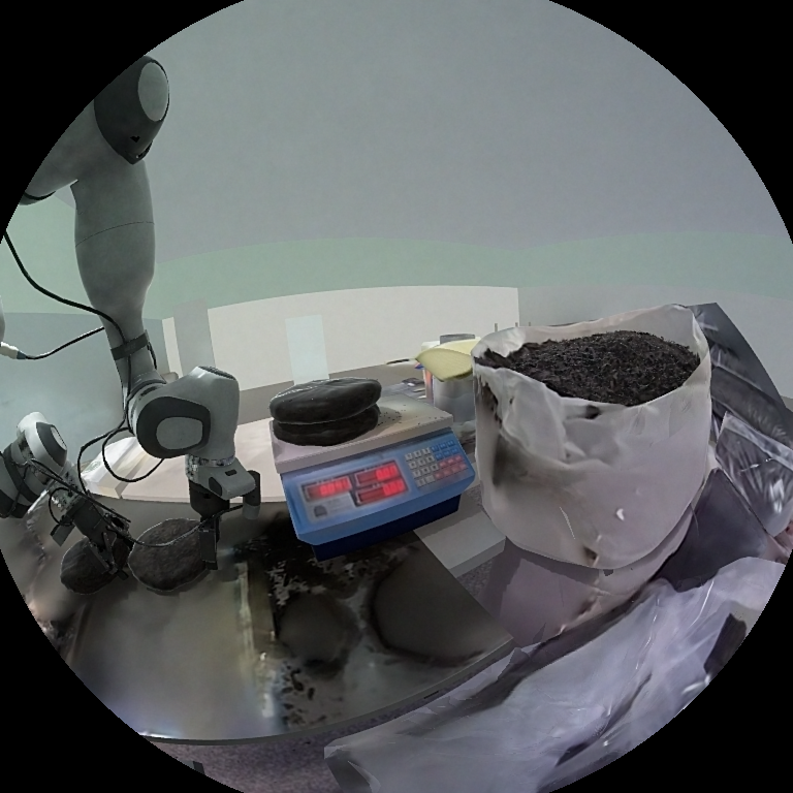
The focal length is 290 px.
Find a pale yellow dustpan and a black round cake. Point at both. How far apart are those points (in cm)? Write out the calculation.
Pale yellow dustpan: at (452, 358), depth ≈ 86.8 cm
Black round cake: at (342, 398), depth ≈ 46.2 cm
Gap in the image plane ≈ 28.2 cm
Depth gap = 86.8 - 46.2 = 40.6 cm
Total distance = √(gap in the image plane² + depth gap²) = √(28.2² + 40.6²) = 49.4 cm
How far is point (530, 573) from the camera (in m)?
0.476
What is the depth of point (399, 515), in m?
0.466
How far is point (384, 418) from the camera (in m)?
0.579
